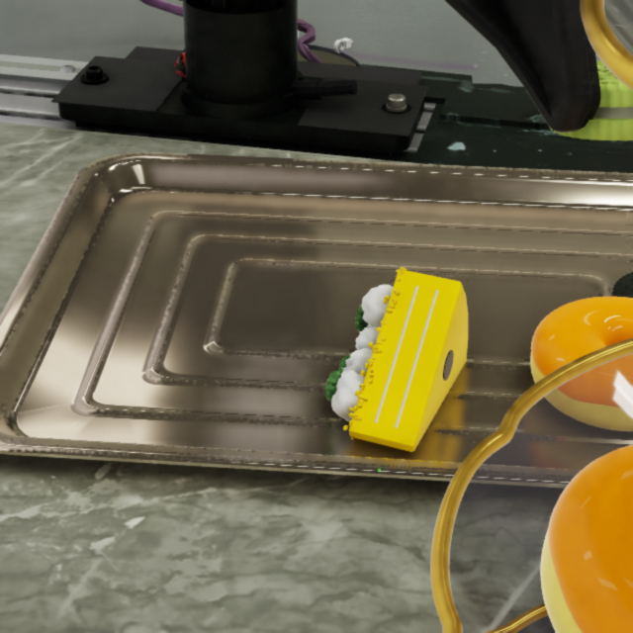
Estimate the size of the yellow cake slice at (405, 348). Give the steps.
Actual size ≈ 6.9 cm
Edge pixels: (366, 440), (437, 276)
Size in the image = sqrt((437 - 366)^2 + (440 - 276)^2) = 179 px
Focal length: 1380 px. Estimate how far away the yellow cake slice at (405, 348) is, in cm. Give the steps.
Depth = focal length * actual size / size in the image = 1380 * 6.9 / 179 = 53.2 cm
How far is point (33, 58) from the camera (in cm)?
86.0
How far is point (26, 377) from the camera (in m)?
0.552
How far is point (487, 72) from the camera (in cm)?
84.0
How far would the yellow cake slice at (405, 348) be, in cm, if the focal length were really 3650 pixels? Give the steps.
Depth = focal length * actual size / size in the image = 3650 * 6.9 / 179 = 140.7 cm
